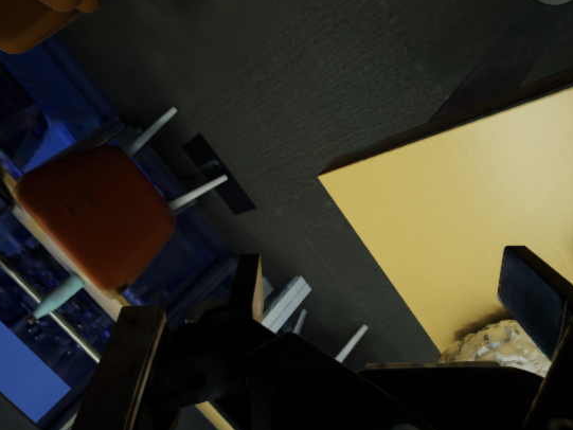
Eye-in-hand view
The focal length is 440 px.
What's the depth of the spot at (366, 266) in this frame? Use a full sentence.
Relative to the camera, the spot at (366, 266) sits at a depth of 1.851 m.
From where this photo was taken, how far away is the spot at (441, 184)? Use a full sentence.
Judging by eye, the spot at (441, 184) is 0.375 m from the camera.
If you measured straight from the spot at (441, 184) to the spot at (366, 266) with a ruler, what would you get? Use a full sentence.
distance from the spot at (441, 184) to the spot at (366, 266) is roughly 1.509 m
Between the spot at (427, 350) and the spot at (482, 160), how far is it? Reply in plain English.
Straight-line distance, the spot at (482, 160) to the spot at (427, 350): 1.829 m.
Say the depth of the spot at (379, 187). Use a full sentence.
The camera sees the spot at (379, 187) at a depth of 0.424 m.
Could you check if the spot at (401, 275) is closer to the camera than 0.2 m? Yes or no?
No.
distance camera the spot at (253, 183)
Use a full sentence.
Measured from the camera, the spot at (253, 183) is 1.986 m away.
